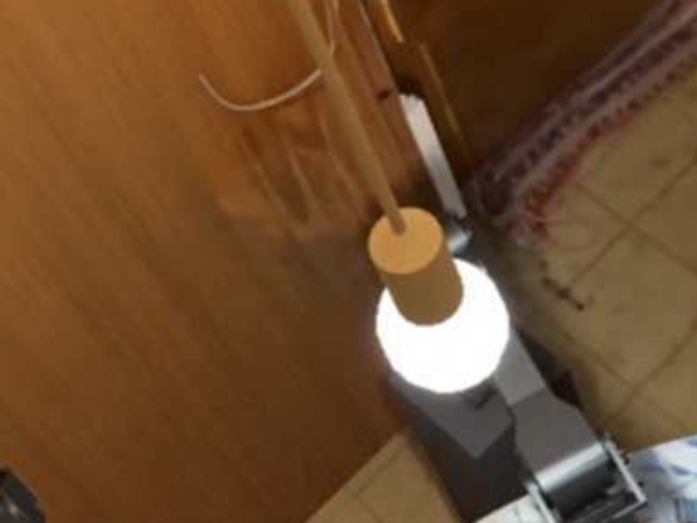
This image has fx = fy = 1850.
[request] Depth estimate for the spot at pixel (560,433), please.
[reply] 1.48 m or so.
[request] distance from camera to the spot at pixel (31,500)?
[reply] Roughly 1.61 m from the viewpoint.
[request] does the spot at pixel (634,489) sit further than 0.6 m away from the lens
[reply] Yes
[request] Based on this photo, what's the distance between the spot at pixel (495,185) and the spot at pixel (527,216)?
[reply] About 0.07 m.
[request] So how far away from us is the spot at pixel (469,435) in this picture?
[reply] Depth: 1.97 m.
[request] Find the depth of the spot at pixel (527,216).
[reply] Close to 2.96 m.
